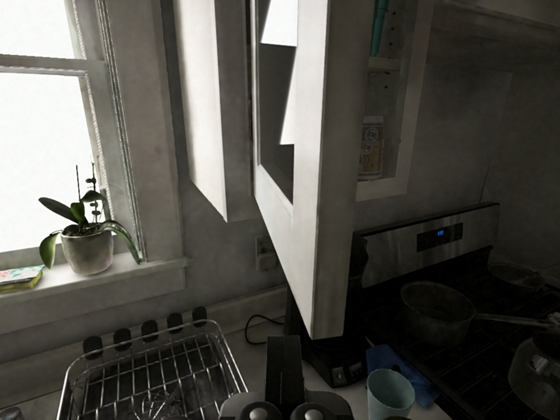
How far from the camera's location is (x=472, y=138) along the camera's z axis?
1169 mm

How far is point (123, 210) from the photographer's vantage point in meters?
0.738

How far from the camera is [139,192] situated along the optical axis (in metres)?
0.665

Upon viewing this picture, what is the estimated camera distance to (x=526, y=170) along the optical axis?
1.154 metres

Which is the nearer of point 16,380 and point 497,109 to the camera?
point 16,380

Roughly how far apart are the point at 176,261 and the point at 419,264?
78.9 cm

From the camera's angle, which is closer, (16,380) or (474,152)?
(16,380)

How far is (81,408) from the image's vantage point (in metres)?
0.615

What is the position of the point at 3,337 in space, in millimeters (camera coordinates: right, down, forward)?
(-620, 286, 654)

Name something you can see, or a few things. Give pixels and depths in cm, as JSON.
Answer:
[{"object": "potted orchid", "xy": [86, 248], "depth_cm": 63.4}, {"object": "cooking pan", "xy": [508, 287], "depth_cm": 96.5}, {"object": "dish rack", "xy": [193, 358], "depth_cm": 77.4}, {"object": "metal whisk", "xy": [178, 393], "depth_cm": 59.8}, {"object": "stove grate", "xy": [466, 403], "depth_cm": 63.3}]

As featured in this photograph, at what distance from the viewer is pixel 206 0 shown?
0.386 m

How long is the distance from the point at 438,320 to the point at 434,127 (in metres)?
0.672

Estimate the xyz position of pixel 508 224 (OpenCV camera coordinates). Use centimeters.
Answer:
(96.6, 6.1, 123.5)

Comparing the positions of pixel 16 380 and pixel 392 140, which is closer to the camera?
pixel 392 140

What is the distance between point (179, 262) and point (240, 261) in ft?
0.631

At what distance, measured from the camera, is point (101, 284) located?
666mm

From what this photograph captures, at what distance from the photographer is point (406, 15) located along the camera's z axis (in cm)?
52.6
